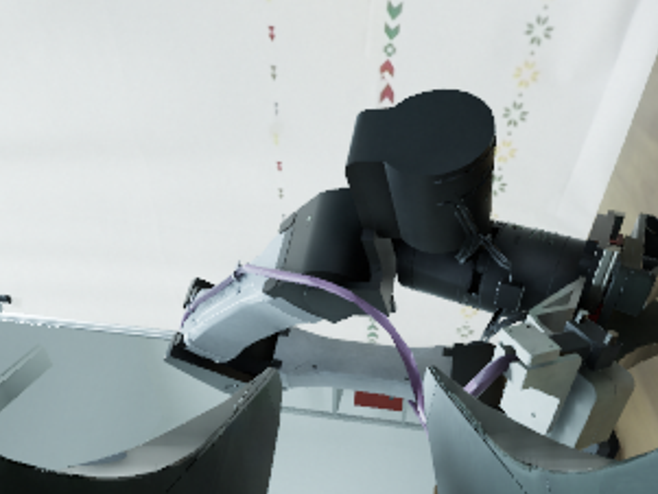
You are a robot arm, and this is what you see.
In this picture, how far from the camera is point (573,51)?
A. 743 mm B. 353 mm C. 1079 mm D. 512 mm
D
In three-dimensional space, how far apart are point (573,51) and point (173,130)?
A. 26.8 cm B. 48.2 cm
B
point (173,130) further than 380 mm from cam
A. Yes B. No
A
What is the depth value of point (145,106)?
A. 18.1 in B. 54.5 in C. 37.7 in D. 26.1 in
D
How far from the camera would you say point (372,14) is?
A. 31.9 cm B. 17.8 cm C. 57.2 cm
C
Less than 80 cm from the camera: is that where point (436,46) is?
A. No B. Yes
B
